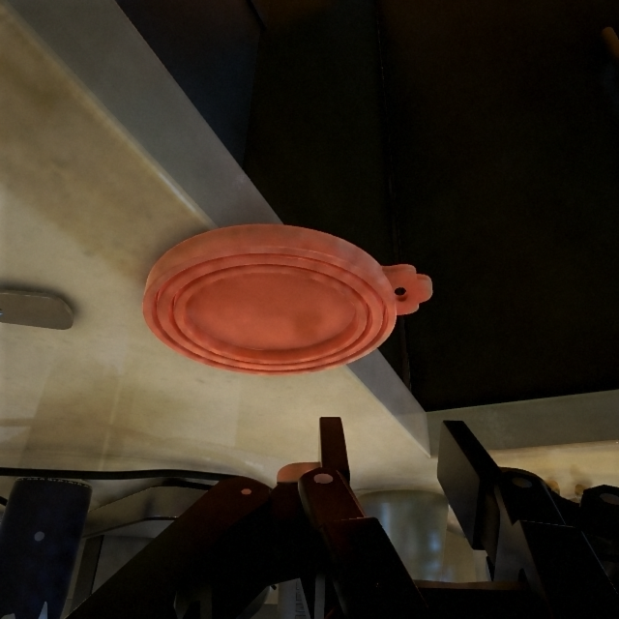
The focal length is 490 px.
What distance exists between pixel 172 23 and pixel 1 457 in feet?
1.27

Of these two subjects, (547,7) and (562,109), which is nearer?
(562,109)

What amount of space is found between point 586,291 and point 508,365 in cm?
9.2

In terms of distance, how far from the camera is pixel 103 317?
203 millimetres

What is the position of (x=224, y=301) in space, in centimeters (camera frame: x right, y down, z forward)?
(-3.1, -0.3, 18.1)

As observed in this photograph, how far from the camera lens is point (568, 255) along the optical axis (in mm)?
440

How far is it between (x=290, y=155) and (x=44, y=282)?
0.16 metres

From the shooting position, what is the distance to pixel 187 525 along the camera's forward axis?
0.10 meters

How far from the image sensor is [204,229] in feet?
0.50

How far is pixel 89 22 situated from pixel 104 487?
1.666ft

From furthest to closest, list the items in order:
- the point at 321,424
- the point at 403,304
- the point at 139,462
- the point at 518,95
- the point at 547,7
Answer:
the point at 547,7, the point at 518,95, the point at 139,462, the point at 403,304, the point at 321,424

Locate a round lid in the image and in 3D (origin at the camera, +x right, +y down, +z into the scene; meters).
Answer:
[280, 282], at (-0.010, -0.009, 0.171)

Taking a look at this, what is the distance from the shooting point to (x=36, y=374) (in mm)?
257

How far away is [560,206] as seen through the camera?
467 millimetres

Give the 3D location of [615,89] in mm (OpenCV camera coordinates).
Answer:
(316, -227, 504)

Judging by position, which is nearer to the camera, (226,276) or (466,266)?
(226,276)

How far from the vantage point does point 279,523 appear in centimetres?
10.9

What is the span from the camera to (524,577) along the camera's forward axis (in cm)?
9.4
